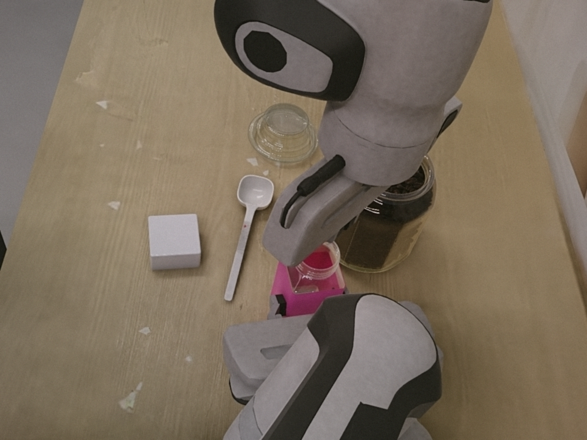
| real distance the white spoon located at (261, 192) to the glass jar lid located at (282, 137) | 3.0 in |
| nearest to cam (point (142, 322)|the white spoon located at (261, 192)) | point (142, 322) |
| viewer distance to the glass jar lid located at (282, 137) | 33.8 in |
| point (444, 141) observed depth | 37.7 in |
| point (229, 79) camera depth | 38.1 in |
